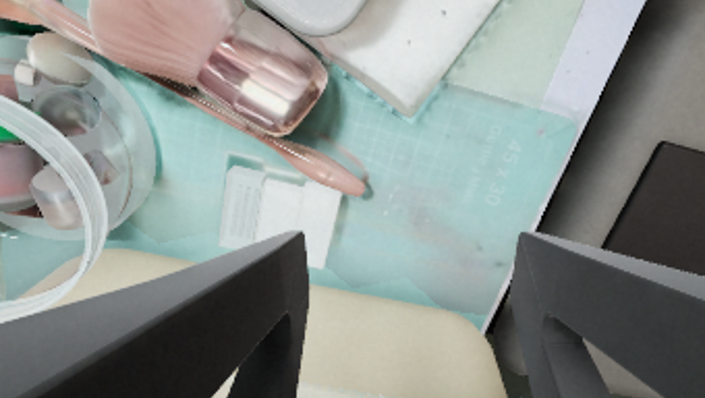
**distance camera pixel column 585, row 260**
45 mm

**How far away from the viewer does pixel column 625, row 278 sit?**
38 mm

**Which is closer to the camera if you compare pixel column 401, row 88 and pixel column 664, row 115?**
pixel column 401, row 88

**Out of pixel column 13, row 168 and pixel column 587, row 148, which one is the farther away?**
pixel column 587, row 148

